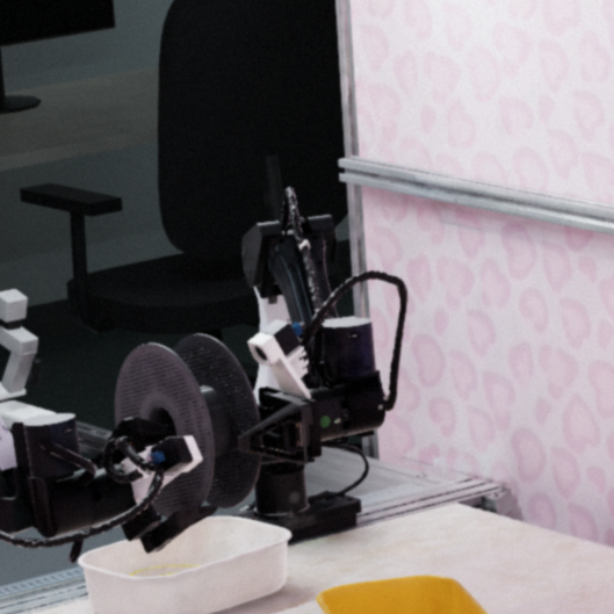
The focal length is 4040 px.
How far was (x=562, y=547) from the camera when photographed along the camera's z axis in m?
4.880

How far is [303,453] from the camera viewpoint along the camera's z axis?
4.468 m

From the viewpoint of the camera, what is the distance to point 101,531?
14.038 feet

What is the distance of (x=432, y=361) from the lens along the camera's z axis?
526.2cm

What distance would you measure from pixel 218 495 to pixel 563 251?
0.672 m

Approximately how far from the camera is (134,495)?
442.1 cm

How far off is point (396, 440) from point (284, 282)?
68.5 cm

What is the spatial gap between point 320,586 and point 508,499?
0.446 metres

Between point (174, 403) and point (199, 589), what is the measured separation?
11.76 inches

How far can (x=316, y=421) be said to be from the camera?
14.713 ft

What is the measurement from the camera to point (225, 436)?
4.506 metres

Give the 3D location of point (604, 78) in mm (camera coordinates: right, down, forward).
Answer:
(358, -275, 4868)

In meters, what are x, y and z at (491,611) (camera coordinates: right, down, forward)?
(0.212, 0.349, 4.639)

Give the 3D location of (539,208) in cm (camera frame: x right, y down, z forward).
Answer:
(28.5, -12.1, 496.8)

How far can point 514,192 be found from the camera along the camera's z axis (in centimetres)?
499.3

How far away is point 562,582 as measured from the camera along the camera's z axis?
15.528ft
